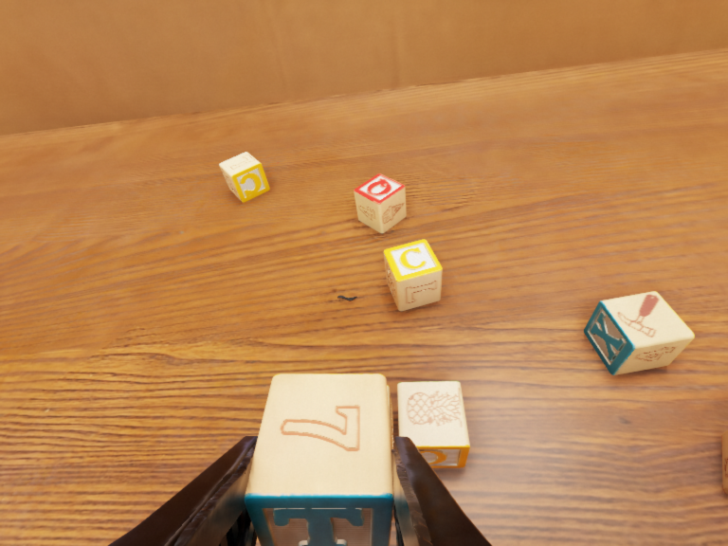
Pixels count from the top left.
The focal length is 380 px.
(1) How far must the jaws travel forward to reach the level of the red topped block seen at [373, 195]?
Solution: 216 mm
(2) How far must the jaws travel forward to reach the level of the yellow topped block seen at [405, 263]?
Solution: 149 mm
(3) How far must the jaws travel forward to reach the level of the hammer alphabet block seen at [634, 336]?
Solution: 89 mm
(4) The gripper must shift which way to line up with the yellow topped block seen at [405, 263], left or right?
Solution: right
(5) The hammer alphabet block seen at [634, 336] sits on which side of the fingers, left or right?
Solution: right
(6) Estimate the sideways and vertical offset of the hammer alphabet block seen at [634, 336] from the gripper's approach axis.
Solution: right: 139 mm; down: 17 mm
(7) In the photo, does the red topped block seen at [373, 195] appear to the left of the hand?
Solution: no
